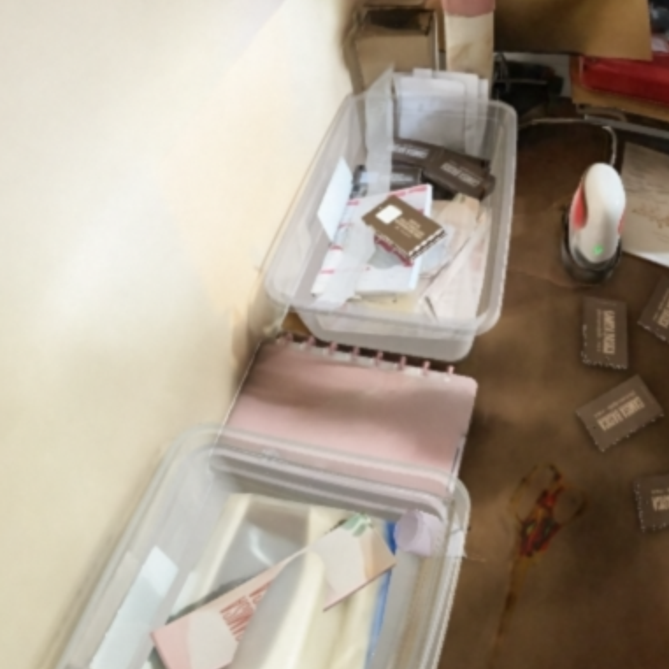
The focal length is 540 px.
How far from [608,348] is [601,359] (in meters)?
0.017

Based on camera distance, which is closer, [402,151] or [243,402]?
[243,402]

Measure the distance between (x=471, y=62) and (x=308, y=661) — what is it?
27.31 inches

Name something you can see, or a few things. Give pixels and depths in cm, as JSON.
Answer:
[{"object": "cardboard box", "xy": [397, 43], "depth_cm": 61.4}, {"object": "clear plastic bin", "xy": [446, 120], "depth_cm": 67.1}, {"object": "bookmark card", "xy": [185, 648], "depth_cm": 33.6}, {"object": "kraft paper", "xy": [555, 13], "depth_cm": 62.1}]

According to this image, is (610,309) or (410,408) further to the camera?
(610,309)

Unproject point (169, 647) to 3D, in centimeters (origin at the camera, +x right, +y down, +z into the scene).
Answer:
(-11.7, 23.0, 33.7)

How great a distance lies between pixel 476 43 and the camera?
61.6 centimetres

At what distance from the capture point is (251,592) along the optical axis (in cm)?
36.6

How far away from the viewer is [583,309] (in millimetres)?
574

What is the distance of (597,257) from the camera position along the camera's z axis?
0.562m

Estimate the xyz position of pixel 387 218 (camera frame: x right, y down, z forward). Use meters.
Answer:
(0.059, -0.128, 0.589)

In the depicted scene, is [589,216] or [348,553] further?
[589,216]

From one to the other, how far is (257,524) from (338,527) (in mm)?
73

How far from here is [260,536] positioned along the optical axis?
0.417 m

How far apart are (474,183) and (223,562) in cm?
51.4

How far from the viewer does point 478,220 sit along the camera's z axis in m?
0.614

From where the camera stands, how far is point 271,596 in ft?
1.181

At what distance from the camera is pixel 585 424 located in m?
0.502
